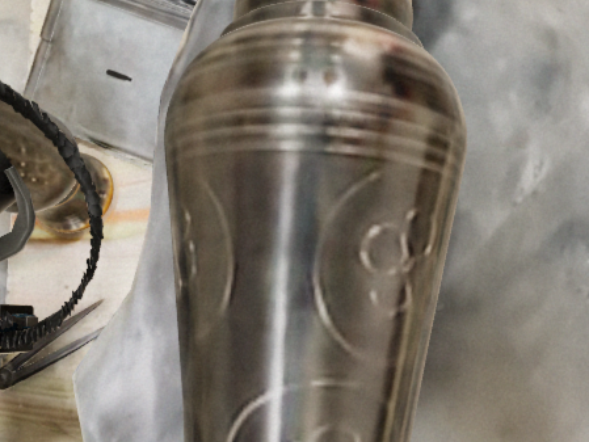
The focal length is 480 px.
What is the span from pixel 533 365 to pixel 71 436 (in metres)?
0.427

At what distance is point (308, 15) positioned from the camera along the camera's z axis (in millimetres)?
128

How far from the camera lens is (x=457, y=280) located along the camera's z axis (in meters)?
0.173

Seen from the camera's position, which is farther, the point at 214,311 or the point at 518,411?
the point at 518,411

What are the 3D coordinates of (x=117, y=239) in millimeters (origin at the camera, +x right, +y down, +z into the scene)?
(-183, 20, 494)

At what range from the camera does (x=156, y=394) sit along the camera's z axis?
7.65 inches

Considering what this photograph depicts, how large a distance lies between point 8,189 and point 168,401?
0.384 ft

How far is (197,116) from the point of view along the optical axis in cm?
12.3

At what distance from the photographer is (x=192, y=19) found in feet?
0.792

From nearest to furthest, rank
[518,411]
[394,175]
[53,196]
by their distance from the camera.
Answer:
[394,175] < [518,411] < [53,196]

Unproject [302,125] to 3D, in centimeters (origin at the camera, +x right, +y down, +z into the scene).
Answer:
(0.2, -2.2, 11.2)

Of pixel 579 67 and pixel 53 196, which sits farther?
pixel 53 196

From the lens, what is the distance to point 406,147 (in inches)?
4.59

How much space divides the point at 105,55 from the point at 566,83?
1.509ft

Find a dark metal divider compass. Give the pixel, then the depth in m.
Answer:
(1, 375), 0.455 m

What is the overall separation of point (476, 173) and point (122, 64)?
44.5 centimetres

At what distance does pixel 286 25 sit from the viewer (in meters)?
0.122

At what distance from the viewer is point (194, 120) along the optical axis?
0.124 metres
